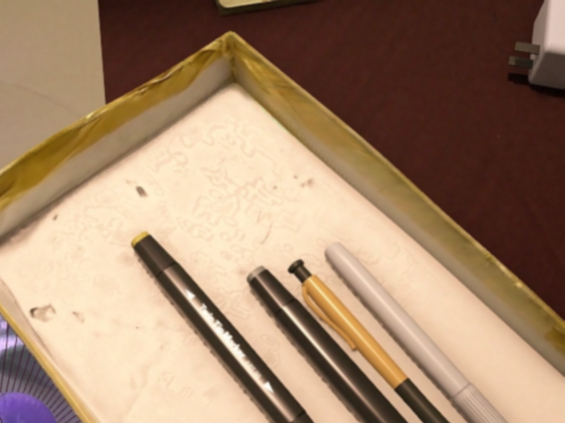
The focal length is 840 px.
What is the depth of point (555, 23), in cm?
46.1
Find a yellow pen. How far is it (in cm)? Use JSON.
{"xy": [383, 361], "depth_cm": 40.7}
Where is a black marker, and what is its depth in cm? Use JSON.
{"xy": [248, 364], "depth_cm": 40.1}
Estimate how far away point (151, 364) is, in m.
0.418
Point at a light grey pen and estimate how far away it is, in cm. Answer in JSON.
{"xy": [356, 277], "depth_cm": 42.2}
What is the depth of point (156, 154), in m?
0.476
